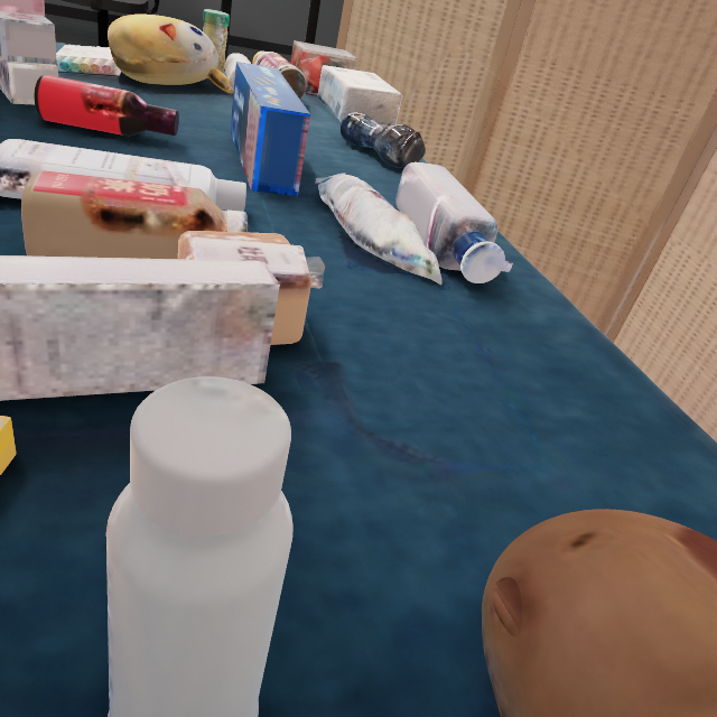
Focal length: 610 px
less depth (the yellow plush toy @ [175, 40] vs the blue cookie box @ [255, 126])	The blue cookie box.
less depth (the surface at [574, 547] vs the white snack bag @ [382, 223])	The surface at [574, 547].
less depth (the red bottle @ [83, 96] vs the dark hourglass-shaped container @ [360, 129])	The red bottle.
